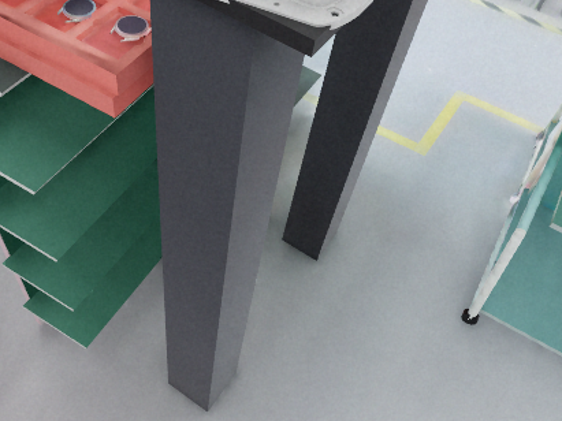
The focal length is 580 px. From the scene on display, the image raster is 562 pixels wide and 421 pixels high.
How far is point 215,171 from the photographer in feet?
2.599

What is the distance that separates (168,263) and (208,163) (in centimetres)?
35.5

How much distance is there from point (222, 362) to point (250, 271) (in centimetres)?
36.6

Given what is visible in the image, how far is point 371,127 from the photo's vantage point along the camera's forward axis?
151.3 cm

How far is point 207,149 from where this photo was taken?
0.768m

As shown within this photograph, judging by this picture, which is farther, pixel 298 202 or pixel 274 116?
pixel 298 202

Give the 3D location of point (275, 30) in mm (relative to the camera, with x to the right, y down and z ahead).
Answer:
(-6, -172, 550)

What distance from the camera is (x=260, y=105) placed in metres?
0.709

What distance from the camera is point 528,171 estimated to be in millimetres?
2314

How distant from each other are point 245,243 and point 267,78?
0.385 metres

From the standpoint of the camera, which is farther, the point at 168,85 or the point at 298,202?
the point at 298,202

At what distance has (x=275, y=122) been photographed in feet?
2.607

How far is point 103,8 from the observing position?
79.9 centimetres

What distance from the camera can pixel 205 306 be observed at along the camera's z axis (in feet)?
3.682

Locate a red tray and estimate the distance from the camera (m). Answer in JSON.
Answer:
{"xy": [69, 84], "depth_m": 0.776}

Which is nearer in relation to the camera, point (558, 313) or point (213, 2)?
point (213, 2)

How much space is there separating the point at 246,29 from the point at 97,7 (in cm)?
34.0

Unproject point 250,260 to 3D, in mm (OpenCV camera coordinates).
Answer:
(-58, 96, 1100)
